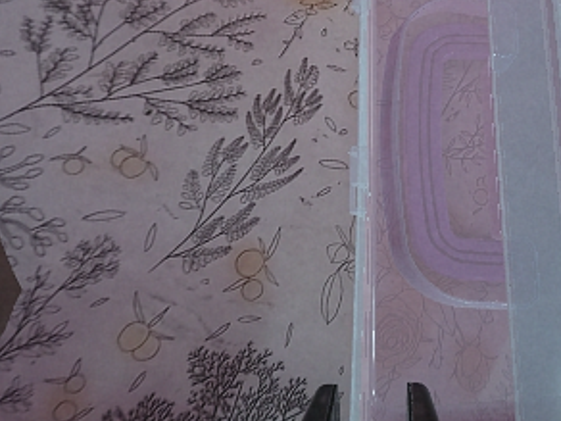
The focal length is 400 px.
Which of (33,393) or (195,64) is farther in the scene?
(195,64)

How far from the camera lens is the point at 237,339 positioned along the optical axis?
16.8 cm

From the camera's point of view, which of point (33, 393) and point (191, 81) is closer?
point (33, 393)

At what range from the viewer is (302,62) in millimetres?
190

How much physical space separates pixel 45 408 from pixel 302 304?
0.091m

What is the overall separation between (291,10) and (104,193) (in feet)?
0.375

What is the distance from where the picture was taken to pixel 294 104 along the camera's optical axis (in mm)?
186

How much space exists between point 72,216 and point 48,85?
54mm

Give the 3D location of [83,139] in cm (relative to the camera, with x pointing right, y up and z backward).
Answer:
(-7.1, 2.8, -18.6)

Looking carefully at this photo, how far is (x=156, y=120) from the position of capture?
0.186 meters

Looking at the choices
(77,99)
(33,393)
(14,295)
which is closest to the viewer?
(14,295)

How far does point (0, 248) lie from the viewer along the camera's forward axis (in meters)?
0.016

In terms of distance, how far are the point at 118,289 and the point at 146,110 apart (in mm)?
72

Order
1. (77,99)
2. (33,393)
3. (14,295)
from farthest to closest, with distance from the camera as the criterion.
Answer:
(77,99), (33,393), (14,295)

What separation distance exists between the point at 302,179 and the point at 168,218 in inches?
2.16

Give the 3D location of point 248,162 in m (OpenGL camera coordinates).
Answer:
(-0.009, 0.021, -0.181)

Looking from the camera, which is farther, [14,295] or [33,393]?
[33,393]

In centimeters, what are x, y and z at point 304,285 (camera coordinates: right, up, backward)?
(1.3, -3.1, -17.1)

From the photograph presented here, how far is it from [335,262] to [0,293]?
0.527ft

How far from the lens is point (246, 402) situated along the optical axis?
16.3cm

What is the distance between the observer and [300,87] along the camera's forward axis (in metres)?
0.188

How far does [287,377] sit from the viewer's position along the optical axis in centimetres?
16.4

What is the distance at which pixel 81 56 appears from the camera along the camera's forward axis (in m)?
0.193
